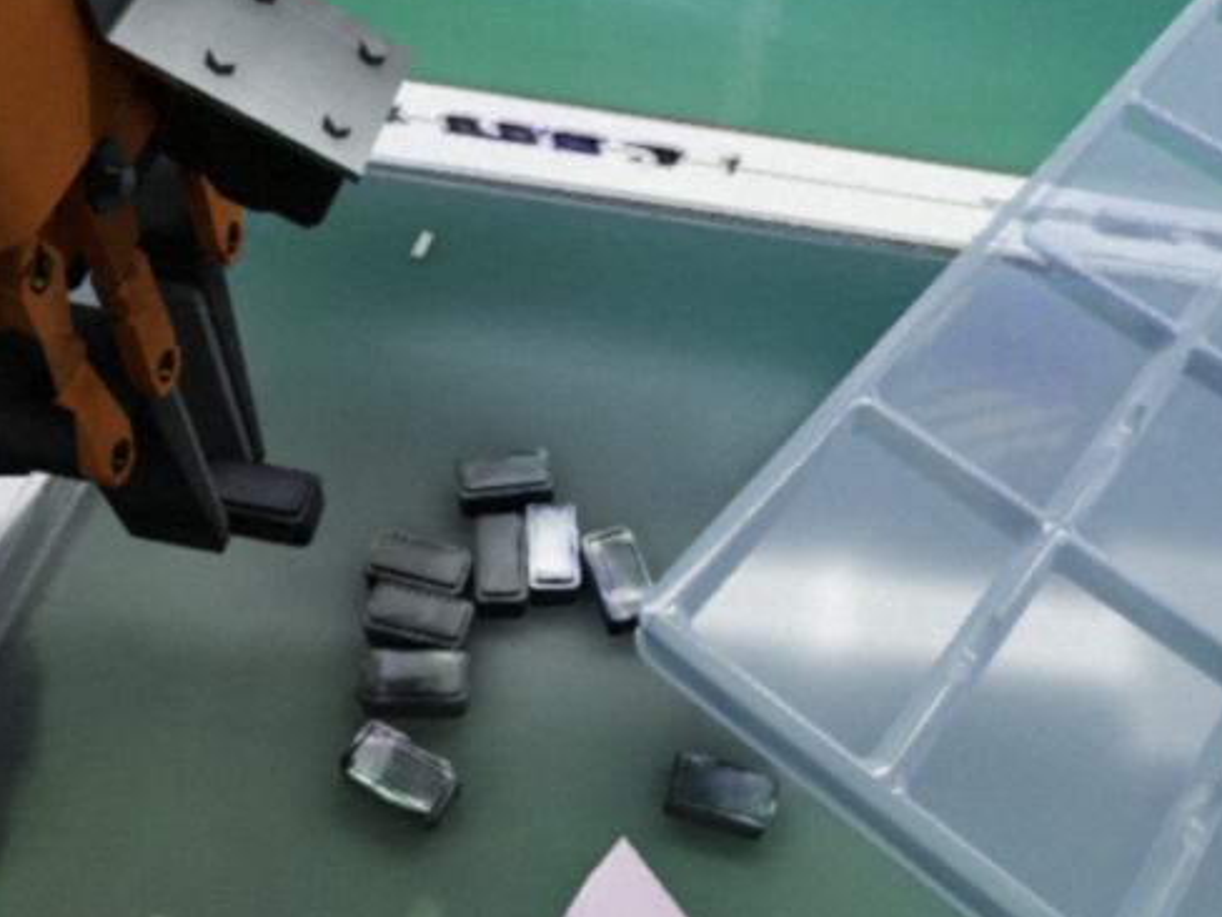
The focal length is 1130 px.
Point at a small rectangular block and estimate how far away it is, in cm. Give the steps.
Location: (404, 772)
Endpoints: (350, 744), (450, 805)
Size in the image = √((450 − 350)² + (805 − 744)²) = 117 px
Physical size ≈ 2.8 cm
Distance = focal length × physical size ÷ size in the image = 1130 × 2.8 ÷ 117 = 27.0 cm
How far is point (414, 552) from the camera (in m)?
0.30
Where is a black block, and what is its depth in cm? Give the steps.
Location: (271, 514)
Endpoints: (255, 538), (268, 463)
Size in the image = √((268 − 255)² + (538 − 463)²) = 76 px
Physical size ≈ 1.7 cm
Distance = focal length × physical size ÷ size in the image = 1130 × 1.7 ÷ 76 = 25.3 cm
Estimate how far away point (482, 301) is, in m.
0.37
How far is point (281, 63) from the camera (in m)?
0.15
